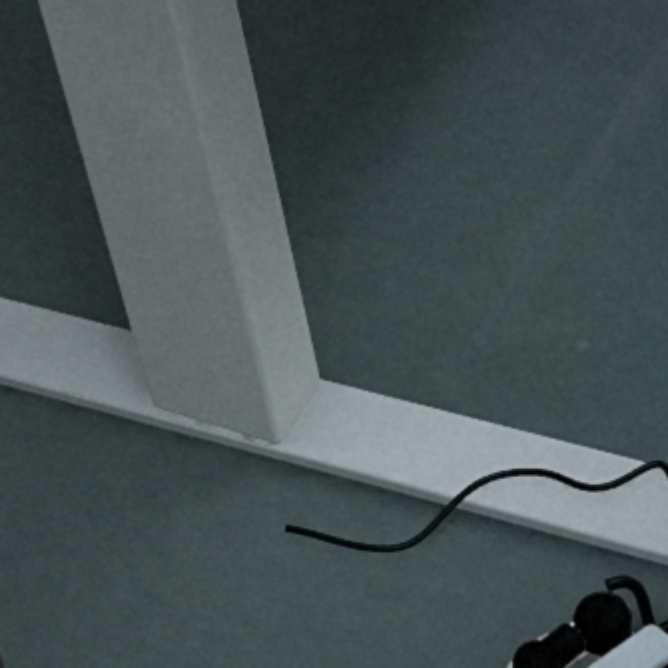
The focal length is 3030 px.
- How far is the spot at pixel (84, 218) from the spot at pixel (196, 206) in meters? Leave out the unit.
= 0.31
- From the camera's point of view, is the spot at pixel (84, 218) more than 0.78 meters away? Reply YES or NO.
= YES
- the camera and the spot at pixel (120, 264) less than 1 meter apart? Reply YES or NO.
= NO
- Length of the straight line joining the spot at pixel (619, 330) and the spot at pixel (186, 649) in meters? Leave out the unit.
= 0.32
